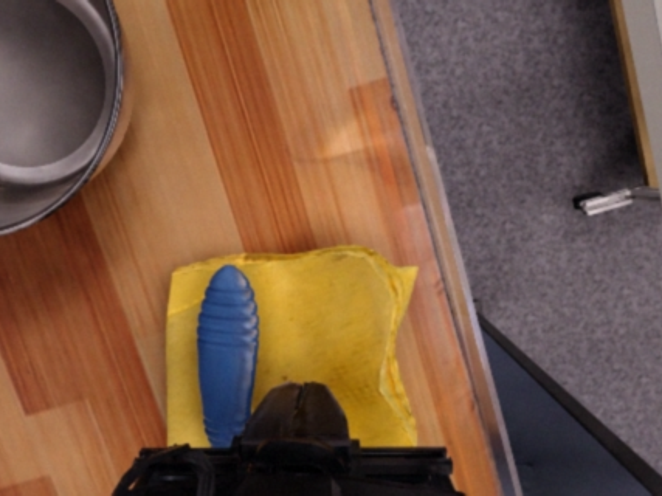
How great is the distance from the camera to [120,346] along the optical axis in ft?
0.747

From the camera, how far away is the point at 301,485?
0.139 metres

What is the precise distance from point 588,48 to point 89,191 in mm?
811

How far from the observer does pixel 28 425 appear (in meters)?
0.232

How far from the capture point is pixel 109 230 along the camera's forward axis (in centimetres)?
21.9

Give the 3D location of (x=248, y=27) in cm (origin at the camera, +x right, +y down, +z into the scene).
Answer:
(-3.4, -9.0, 20.8)

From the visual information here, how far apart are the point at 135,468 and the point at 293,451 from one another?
5.6cm

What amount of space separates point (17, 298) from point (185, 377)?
83 millimetres

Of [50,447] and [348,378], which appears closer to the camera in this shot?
[348,378]

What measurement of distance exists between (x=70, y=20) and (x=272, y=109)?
88 mm

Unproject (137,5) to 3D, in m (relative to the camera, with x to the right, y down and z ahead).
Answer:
(-0.079, -0.098, 0.205)

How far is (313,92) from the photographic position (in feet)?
0.698

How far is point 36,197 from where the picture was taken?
0.685 ft

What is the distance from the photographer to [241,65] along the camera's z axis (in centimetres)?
21.0

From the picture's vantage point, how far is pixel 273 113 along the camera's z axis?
21.4 cm

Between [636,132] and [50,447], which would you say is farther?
[636,132]

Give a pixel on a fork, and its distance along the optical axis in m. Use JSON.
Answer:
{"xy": [234, 295], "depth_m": 0.201}

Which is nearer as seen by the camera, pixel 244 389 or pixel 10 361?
pixel 244 389
